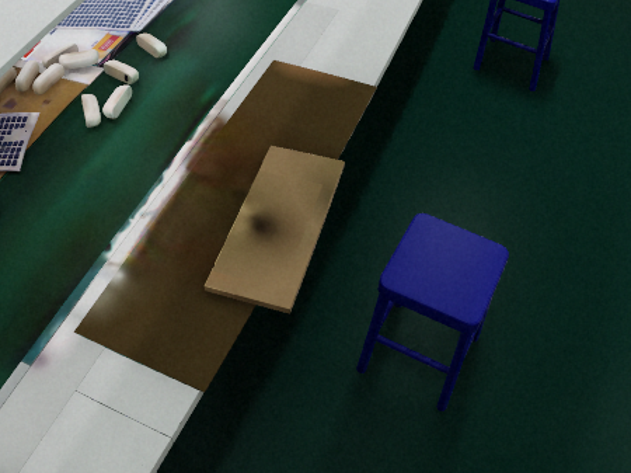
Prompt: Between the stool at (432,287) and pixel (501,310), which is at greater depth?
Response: pixel (501,310)

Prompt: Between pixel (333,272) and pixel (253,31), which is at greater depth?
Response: pixel (333,272)

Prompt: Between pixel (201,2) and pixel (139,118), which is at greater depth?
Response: pixel (201,2)

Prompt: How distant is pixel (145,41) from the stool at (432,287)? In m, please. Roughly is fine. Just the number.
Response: 1.0

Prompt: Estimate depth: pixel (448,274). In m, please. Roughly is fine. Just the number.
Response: 1.8

